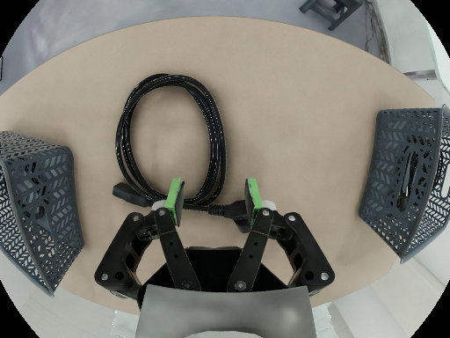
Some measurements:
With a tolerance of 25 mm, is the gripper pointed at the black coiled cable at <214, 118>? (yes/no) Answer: no
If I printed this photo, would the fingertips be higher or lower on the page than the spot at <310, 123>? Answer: lower
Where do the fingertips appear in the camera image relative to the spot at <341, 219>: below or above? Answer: above
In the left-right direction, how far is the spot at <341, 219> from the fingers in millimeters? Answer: right 214 mm
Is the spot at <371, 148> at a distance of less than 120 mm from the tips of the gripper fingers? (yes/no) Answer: no
